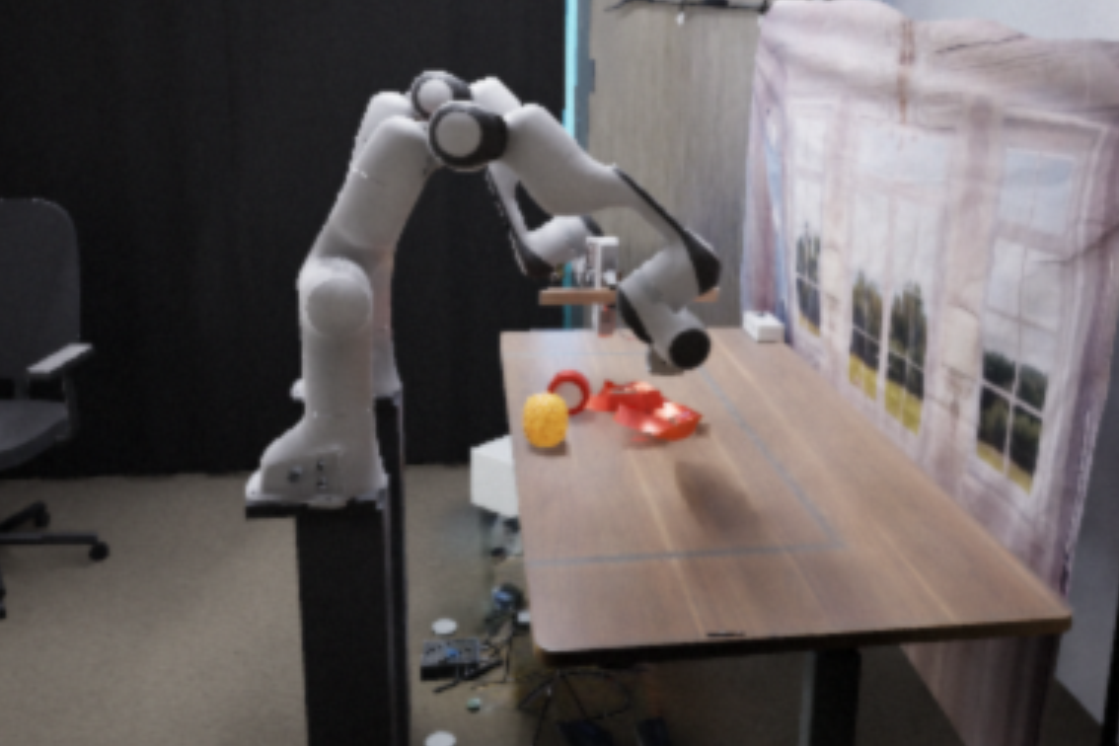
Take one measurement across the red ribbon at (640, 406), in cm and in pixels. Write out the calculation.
True size: about 31.8 cm
Edge pixels: (547, 384), (698, 421)
Apparent size = sqrt((698 - 547)^2 + (421 - 384)^2) = 155 px
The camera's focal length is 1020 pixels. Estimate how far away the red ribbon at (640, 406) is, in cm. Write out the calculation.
Depth = focal length * true size / apparent size = 1020 * 31.8 / 155 = 209.3 cm
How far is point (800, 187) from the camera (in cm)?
244.3
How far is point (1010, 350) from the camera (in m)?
1.587
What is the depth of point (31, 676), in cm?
264.0
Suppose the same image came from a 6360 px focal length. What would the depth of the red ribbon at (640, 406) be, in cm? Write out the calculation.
Depth = focal length * true size / apparent size = 6360 * 31.8 / 155 = 1304.8 cm
